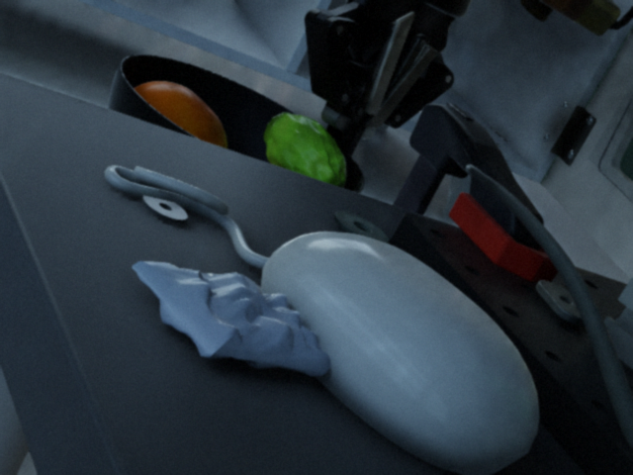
How far back from the lens is the white mouse at 451,420 in cm? Round it.
31 centimeters
Distance between the spot at 58,301 and the grey washer at 170,213 please
I need it in cm. Round it.
8 centimeters
Which is nearer in depth, the spot at 508,136 or the grey washer at 170,213?
the grey washer at 170,213
how much farther is the spot at 595,167 compared to the spot at 58,301
I need it in cm. Round it.
75 centimeters
